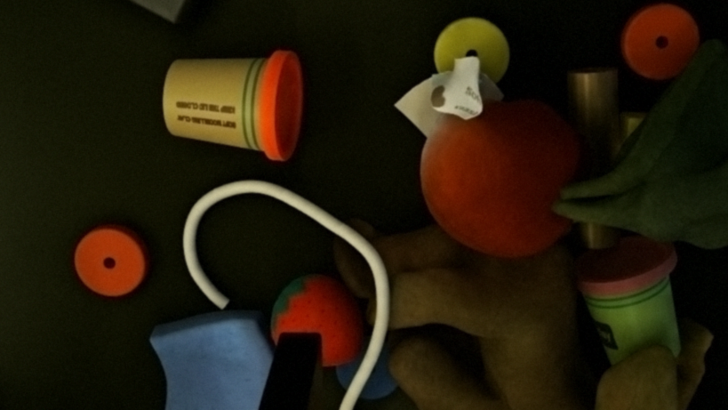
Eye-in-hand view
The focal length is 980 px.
<question>Report the depth value at the orange disc at (99,281).</question>
<answer>Approx. 0.515 m</answer>
<question>How far off is pixel (455,409) from whoever took this picture?</question>
<answer>Approx. 0.483 m</answer>
<question>Length of the straight line joining the orange disc at (99,281) and the white string at (358,242)?</question>
<answer>Approx. 0.142 m</answer>
<question>Estimate the true distance between the brown plush toy at (519,334) and pixel (455,409).</question>
<answer>Approx. 0.055 m</answer>
<question>Depth of the white string at (358,242) from the viewer?</question>
<answer>Approx. 0.477 m</answer>
<question>Depth to the brown plush toy at (519,334), please.</question>
<answer>Approx. 0.458 m</answer>
<question>Pixel (35,377) from pixel (184,141), distance?</question>
<answer>Approx. 0.158 m</answer>
